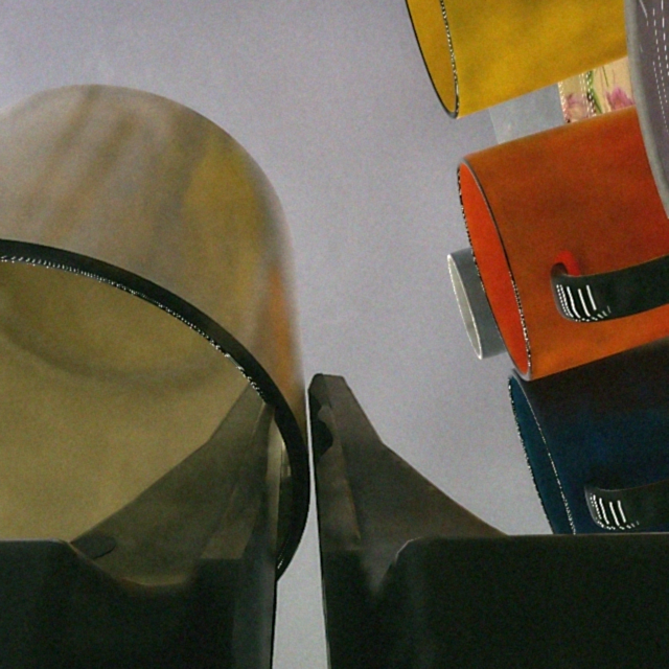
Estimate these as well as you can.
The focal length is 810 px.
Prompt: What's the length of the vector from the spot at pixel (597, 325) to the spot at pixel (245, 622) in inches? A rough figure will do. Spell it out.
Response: nine inches

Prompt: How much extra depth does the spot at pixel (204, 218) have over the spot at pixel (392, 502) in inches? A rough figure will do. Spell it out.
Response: two inches

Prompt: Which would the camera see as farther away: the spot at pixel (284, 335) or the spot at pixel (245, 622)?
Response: the spot at pixel (284, 335)

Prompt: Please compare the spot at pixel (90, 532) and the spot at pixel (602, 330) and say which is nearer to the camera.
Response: the spot at pixel (90, 532)

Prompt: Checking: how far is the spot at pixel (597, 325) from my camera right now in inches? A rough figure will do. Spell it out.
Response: eleven inches

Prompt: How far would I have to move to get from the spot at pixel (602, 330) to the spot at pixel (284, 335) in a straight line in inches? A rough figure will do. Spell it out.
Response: seven inches

